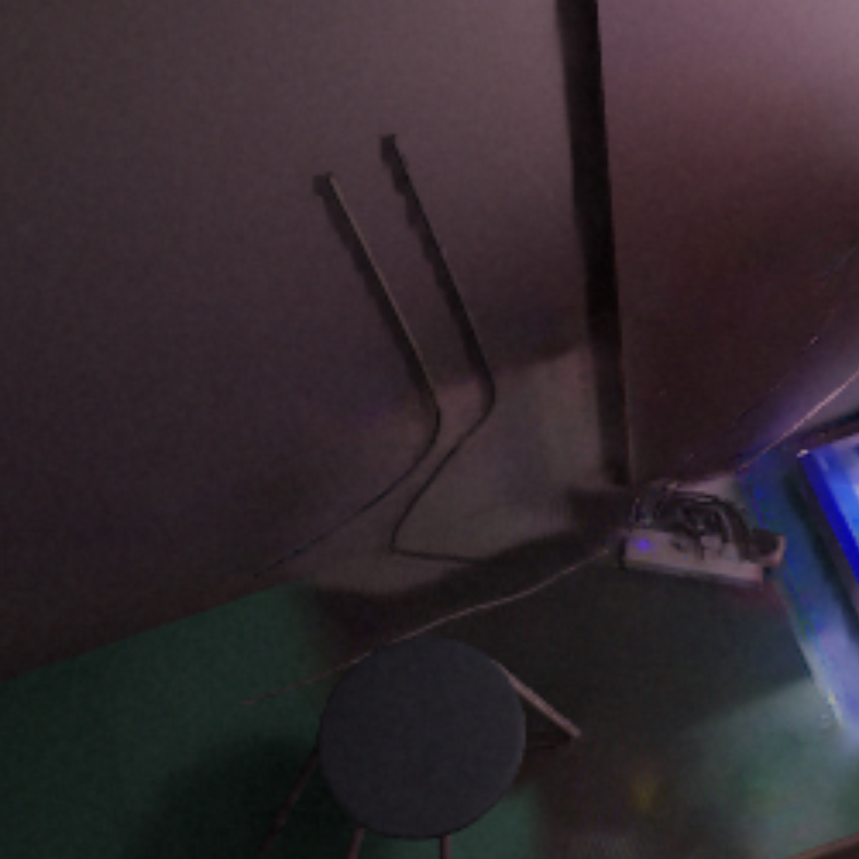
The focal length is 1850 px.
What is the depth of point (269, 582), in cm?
329.3
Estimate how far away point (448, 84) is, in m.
2.340
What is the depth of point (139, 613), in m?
3.245
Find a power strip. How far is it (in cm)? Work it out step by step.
Location: (716, 561)
Edges: (629, 536), (779, 562)
Size in the image = √((779 - 629)² + (562 - 536)²) = 152 px
Actual size ≈ 26.6 cm
Depth = focal length × actual size / size in the image = 1850 × 26.6 / 152 = 323.8 cm
